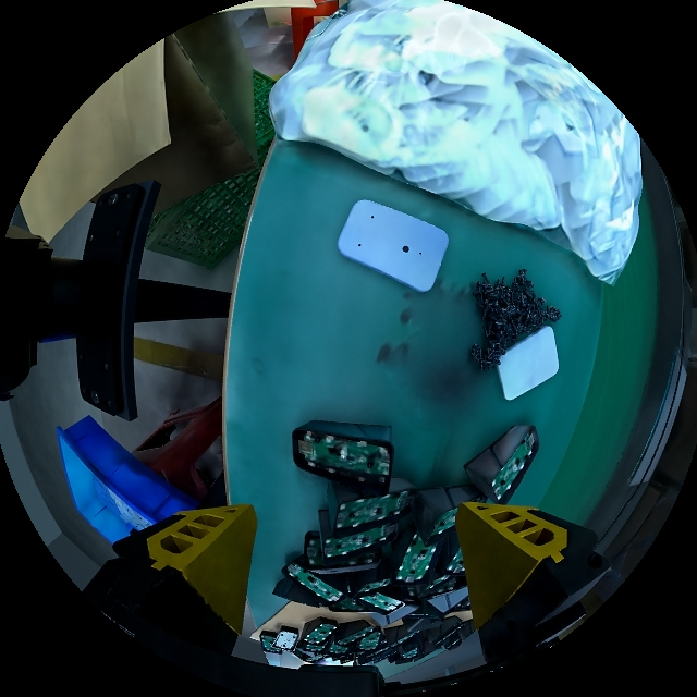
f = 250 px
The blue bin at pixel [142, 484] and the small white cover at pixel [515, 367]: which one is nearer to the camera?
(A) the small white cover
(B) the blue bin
(A) the small white cover

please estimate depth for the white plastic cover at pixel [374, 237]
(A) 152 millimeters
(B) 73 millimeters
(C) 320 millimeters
(A) 152 millimeters

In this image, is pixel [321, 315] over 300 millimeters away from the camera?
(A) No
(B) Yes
(A) No

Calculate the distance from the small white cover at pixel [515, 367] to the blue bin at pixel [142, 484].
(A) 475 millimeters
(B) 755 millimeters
(B) 755 millimeters

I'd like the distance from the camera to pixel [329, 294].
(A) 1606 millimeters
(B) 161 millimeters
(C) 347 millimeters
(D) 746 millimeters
(B) 161 millimeters

